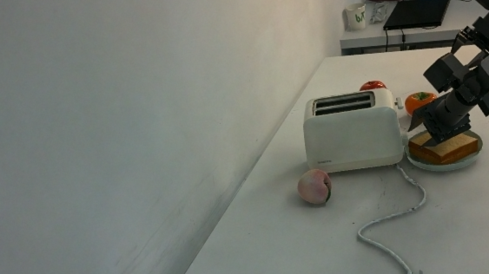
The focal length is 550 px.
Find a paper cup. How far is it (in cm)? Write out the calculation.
Pixel: (354, 14)
Opposite edges: (354, 3), (361, 29)
Apparent span = √((361 − 354)² + (29 − 3)²) = 27 px
True span ≈ 11.7 cm
Distance from the camera = focal length × true span / apparent span = 550 × 11.7 / 27 = 238.3 cm
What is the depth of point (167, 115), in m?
1.113
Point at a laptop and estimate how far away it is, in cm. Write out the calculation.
Pixel: (418, 18)
Opposite edges: (389, 16), (446, 10)
Apparent span = √((446 − 389)² + (16 − 10)²) = 57 px
True span ≈ 22.5 cm
Distance from the camera = focal length × true span / apparent span = 550 × 22.5 / 57 = 217.1 cm
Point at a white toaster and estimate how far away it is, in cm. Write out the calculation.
Pixel: (365, 126)
Opposite edges: (304, 136), (399, 125)
Apparent span = √((399 − 304)² + (136 − 125)²) = 96 px
True span ≈ 21.9 cm
Distance from the camera = focal length × true span / apparent span = 550 × 21.9 / 96 = 125.5 cm
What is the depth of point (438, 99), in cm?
125.2
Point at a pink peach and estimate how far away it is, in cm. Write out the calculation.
Pixel: (313, 180)
Opposite edges: (297, 186), (331, 186)
Apparent span = 331 − 297 = 34 px
True span ≈ 7.9 cm
Distance from the camera = focal length × true span / apparent span = 550 × 7.9 / 34 = 127.8 cm
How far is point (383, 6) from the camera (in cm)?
242.4
